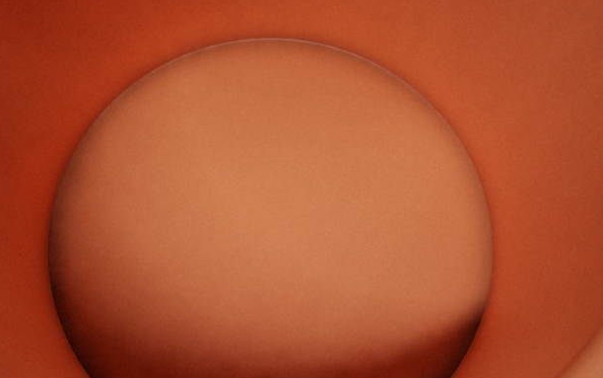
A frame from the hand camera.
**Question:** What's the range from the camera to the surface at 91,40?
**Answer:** 79 mm

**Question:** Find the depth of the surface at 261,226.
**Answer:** 84 mm

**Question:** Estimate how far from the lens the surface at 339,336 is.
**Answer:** 81 mm

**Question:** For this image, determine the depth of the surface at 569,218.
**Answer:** 64 mm

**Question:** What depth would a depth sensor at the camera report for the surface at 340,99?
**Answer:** 89 mm

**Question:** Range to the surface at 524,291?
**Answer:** 70 mm

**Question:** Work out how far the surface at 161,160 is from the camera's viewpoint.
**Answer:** 87 mm

